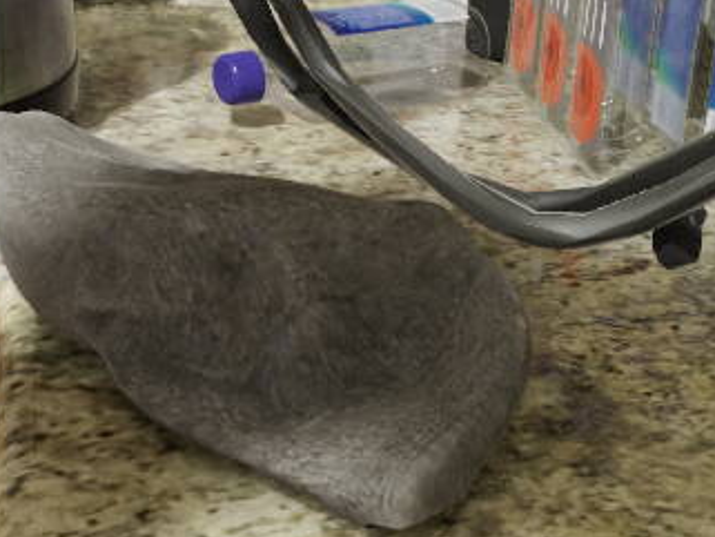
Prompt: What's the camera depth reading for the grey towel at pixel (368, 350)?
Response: Around 572 mm

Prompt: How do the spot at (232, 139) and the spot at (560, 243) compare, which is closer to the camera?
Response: The spot at (560, 243)

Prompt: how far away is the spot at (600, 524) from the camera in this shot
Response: Around 524 mm

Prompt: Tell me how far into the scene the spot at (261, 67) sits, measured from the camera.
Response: Around 847 mm

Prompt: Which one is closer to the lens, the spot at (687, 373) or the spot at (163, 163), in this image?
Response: The spot at (687, 373)

